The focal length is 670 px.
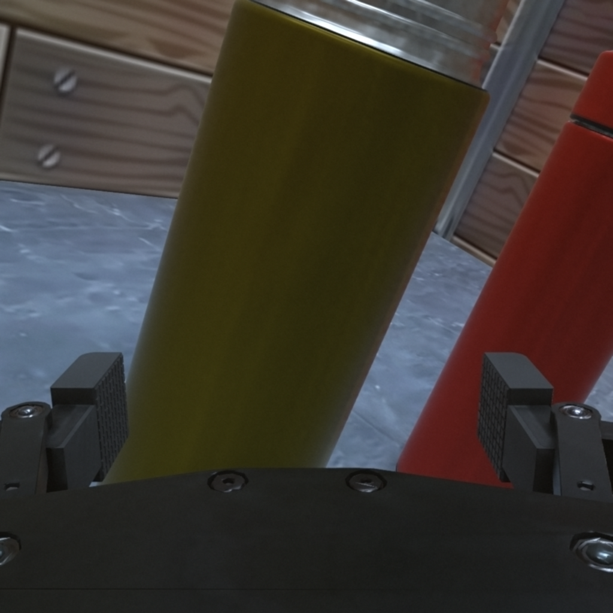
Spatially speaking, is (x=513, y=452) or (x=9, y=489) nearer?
(x=9, y=489)

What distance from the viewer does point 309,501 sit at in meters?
0.074

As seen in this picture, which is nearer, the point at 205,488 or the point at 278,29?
the point at 205,488

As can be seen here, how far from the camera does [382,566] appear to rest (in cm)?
6.3

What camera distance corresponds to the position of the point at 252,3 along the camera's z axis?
0.144 m

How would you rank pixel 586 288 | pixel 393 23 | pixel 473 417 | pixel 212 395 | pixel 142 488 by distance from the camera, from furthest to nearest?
pixel 473 417 > pixel 586 288 > pixel 212 395 > pixel 393 23 > pixel 142 488

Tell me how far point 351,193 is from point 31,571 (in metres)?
0.102

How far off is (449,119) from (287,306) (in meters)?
0.054

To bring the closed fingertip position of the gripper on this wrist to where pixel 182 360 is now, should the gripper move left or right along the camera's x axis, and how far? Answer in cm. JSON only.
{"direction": "left", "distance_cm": 3.0}

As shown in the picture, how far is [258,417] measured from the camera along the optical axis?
0.548 feet

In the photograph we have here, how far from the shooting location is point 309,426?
174mm

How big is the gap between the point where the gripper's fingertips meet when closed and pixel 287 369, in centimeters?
3.1

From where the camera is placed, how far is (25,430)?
9.8 centimetres

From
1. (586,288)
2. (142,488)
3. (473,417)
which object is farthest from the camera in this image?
(473,417)

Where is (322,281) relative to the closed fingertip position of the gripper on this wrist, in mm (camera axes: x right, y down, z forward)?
(4, -24, 22)

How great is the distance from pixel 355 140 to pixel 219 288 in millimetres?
46

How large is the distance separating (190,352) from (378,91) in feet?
0.248

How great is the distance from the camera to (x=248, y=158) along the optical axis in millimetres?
147

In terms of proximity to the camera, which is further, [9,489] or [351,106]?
[351,106]

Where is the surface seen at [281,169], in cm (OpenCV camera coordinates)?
(-0.5, -3.0, 14.4)

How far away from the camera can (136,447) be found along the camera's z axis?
7.15 inches

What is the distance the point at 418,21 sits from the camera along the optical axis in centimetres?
13.6

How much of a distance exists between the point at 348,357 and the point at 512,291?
152 millimetres

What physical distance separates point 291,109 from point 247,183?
0.062 feet

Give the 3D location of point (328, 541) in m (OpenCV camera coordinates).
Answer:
(0.002, 0.024, 0.067)

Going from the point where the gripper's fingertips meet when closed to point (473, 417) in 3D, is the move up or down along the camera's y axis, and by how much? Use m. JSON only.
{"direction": "down", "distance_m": 0.034}

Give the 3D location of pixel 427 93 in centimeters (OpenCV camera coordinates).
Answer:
(2.5, -4.4, 13.9)
